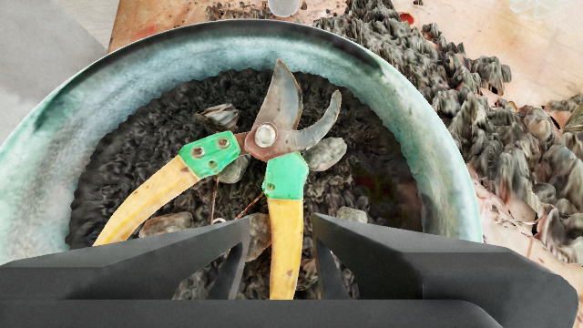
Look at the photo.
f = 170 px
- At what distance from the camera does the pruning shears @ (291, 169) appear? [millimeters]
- 106 millimeters.
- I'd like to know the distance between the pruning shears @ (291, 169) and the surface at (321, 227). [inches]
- Roughly 1.7 inches in a straight line.
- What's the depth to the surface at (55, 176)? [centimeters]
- The depth is 10.9 centimeters.
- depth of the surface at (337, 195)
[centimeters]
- The surface at (337, 195) sits about 13.3 centimeters away.
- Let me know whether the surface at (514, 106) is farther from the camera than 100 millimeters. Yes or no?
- yes
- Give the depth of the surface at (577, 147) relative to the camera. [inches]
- Its depth is about 6.7 inches.
